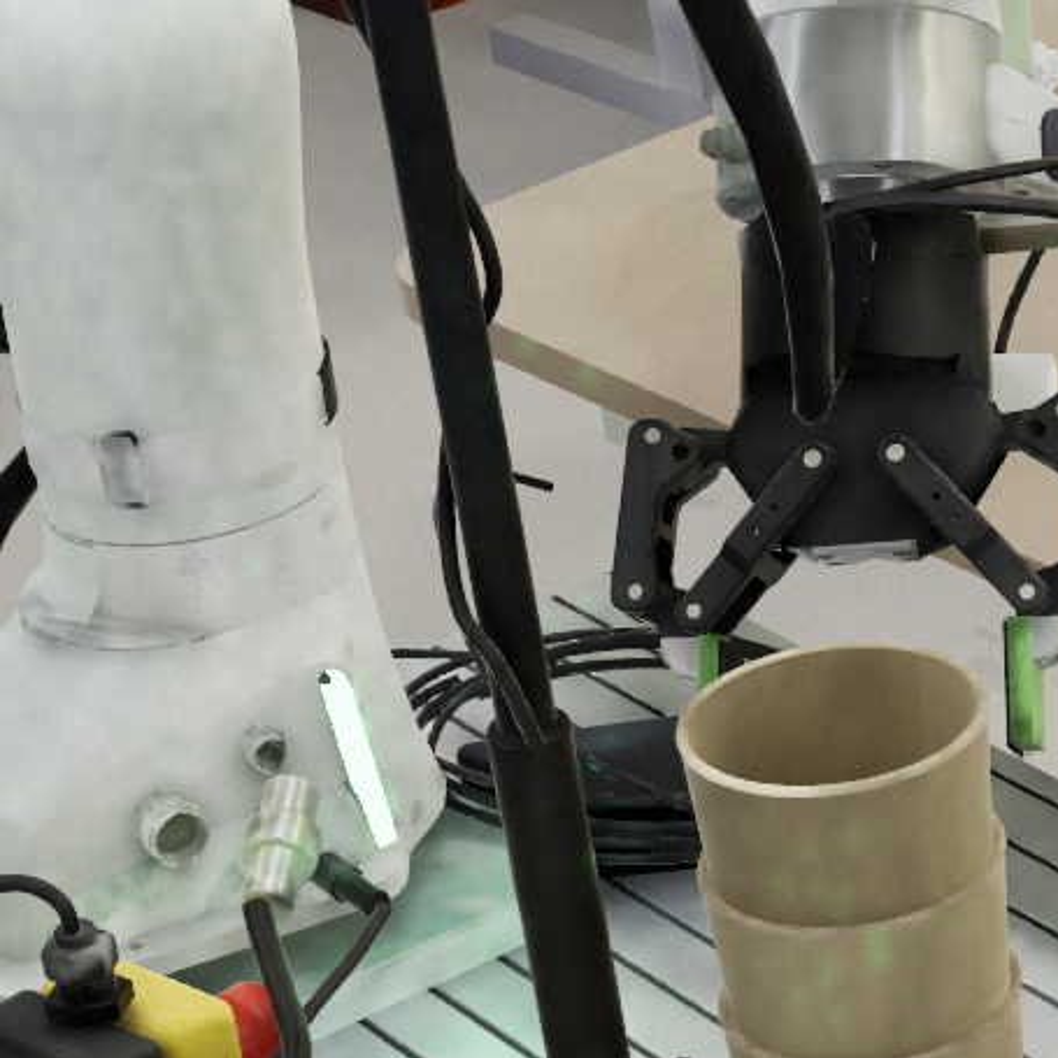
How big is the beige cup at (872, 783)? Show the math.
Actual size ≈ 8.4 cm
Edges: (688, 788), (990, 781)
Size in the image = √((990 − 688)² + (788 − 781)²) = 302 px
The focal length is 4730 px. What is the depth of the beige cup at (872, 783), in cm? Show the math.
Distance from the camera = focal length × actual size ÷ size in the image = 4730 × 8.4 ÷ 302 = 131.6 cm
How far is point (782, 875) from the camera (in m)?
1.31
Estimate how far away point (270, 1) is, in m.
1.54
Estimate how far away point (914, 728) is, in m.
1.37
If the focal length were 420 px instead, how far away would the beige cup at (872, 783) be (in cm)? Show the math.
Distance from the camera = focal length × actual size ÷ size in the image = 420 × 8.4 ÷ 302 = 11.7 cm
